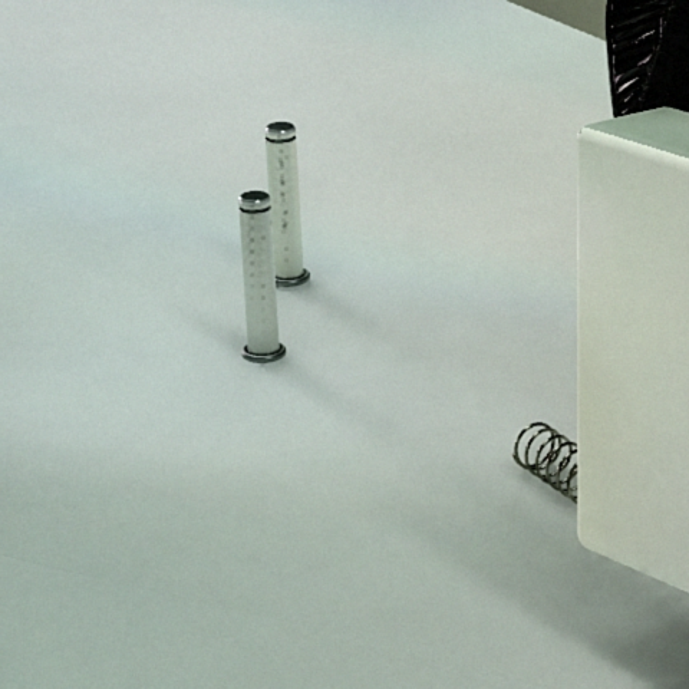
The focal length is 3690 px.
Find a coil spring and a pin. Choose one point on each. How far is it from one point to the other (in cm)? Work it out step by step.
Coil spring: pixel (526, 465), depth ≈ 115.2 cm
Pin: pixel (257, 287), depth ≈ 122.7 cm
Gap in the image plane ≈ 10.6 cm
Depth gap = 122.7 - 115.2 = 7.5 cm
Total distance = √(gap in the image plane² + depth gap²) = √(10.6² + 7.5²) = 13.0 cm
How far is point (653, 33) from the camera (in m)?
1.017
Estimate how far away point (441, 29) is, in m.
1.548
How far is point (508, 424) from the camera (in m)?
1.188
